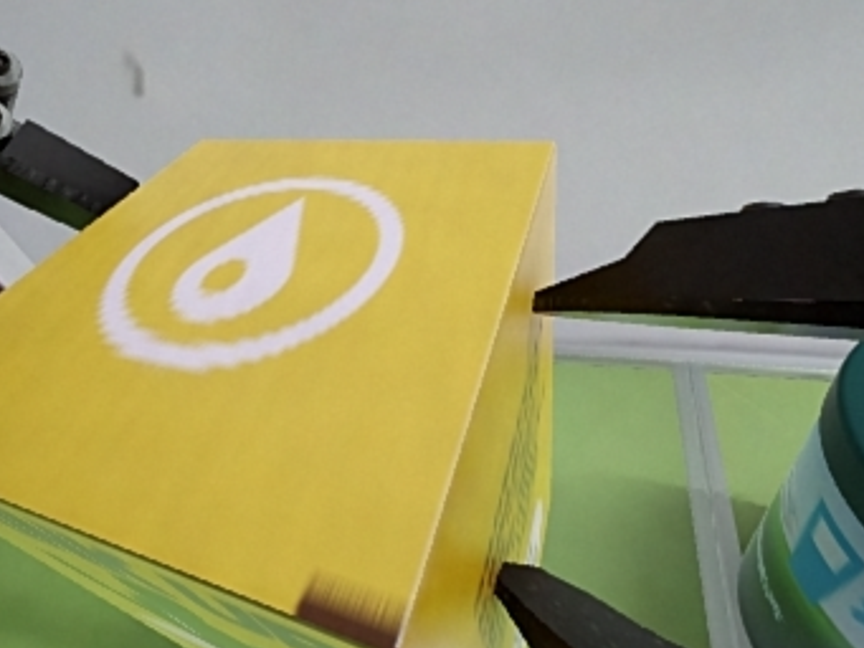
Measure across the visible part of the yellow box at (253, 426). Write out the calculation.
Actual size ≈ 11.1 cm
Edge pixels: (156, 630), (390, 139)
Size in the image = √((390 - 156)² + (630 - 139)²) = 544 px
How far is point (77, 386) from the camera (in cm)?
7.5
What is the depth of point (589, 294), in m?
0.084
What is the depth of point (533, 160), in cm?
10.2
